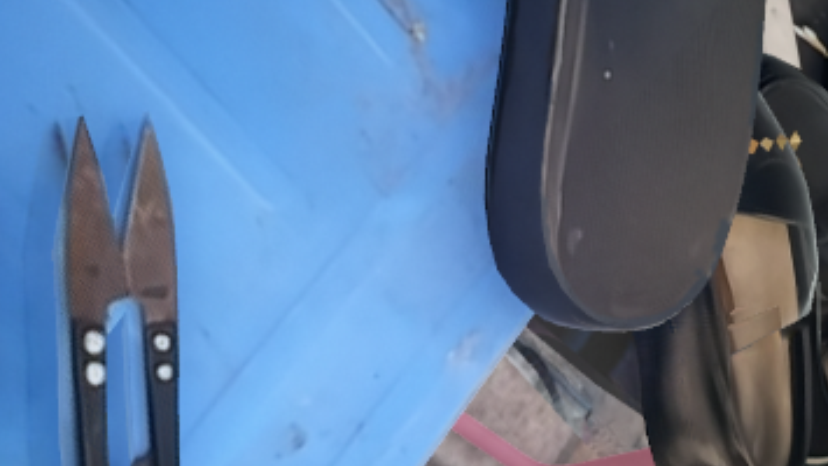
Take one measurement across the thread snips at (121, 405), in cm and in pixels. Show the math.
True size: about 3.0 cm
Edge pixels: (58, 408), (179, 404)
Size in the image = sqrt((179 - 58)^2 + (408 - 404)^2) = 121 px
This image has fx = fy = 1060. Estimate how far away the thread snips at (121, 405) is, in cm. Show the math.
Depth = focal length * true size / size in the image = 1060 * 3.0 / 121 = 26.3 cm
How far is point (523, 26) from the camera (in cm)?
30.0
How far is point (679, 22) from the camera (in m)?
0.317
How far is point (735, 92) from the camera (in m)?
0.325
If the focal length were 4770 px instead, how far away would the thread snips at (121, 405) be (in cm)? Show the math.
Depth = focal length * true size / size in the image = 4770 * 3.0 / 121 = 118.3 cm
